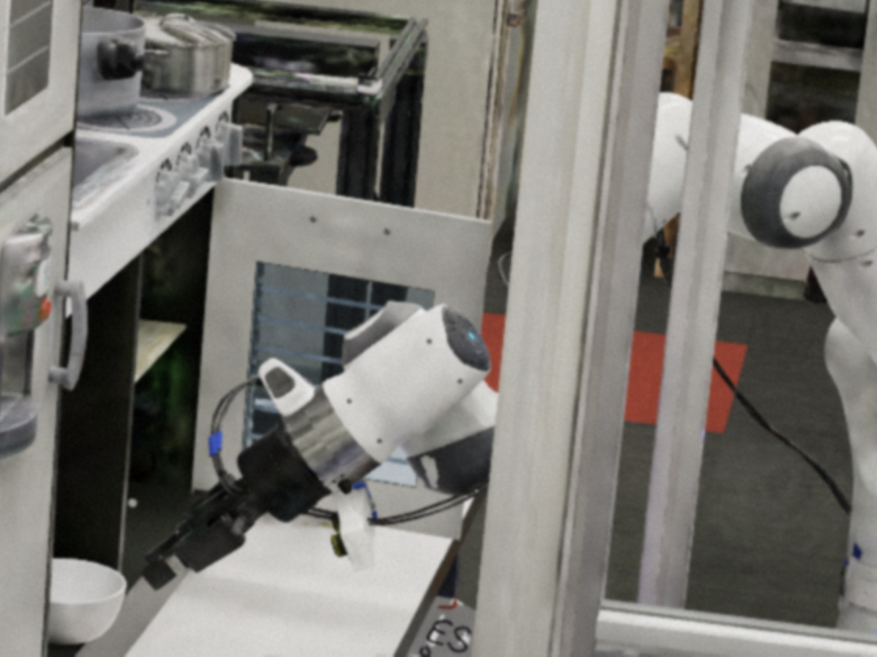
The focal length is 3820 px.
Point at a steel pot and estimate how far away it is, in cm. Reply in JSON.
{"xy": [163, 61], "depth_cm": 373.4}
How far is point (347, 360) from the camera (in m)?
3.368
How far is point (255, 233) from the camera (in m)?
3.863
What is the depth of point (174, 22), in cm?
379.5
